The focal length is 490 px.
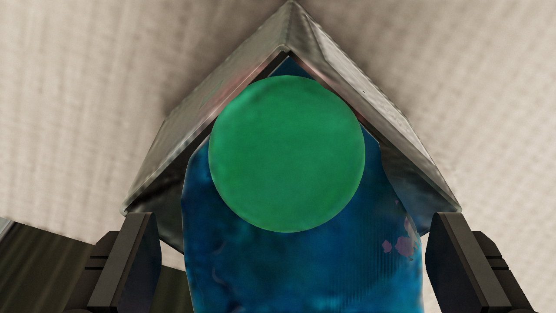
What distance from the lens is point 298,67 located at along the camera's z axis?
0.258m

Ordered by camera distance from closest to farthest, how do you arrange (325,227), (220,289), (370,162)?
(220,289)
(325,227)
(370,162)

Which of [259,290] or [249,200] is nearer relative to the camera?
[249,200]

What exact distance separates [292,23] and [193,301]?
0.124 metres

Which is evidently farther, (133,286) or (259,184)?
(259,184)

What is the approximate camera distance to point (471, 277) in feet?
0.378

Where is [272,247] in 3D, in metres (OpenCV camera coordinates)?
(-0.002, 0.040, 0.216)

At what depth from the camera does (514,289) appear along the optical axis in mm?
117

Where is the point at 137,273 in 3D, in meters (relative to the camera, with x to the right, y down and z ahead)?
(-0.036, 0.030, 0.124)

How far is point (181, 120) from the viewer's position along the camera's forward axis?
237 mm

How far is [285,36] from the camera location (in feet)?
0.599

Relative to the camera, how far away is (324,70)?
0.194 metres

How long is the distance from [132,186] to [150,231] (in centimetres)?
8.8

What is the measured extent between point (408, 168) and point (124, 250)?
0.546 ft

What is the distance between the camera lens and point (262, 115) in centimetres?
16.8

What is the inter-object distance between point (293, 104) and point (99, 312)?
0.092m

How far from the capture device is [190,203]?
0.209 m

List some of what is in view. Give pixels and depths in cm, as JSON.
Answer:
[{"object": "green ball", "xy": [280, 184], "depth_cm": 16.5}]
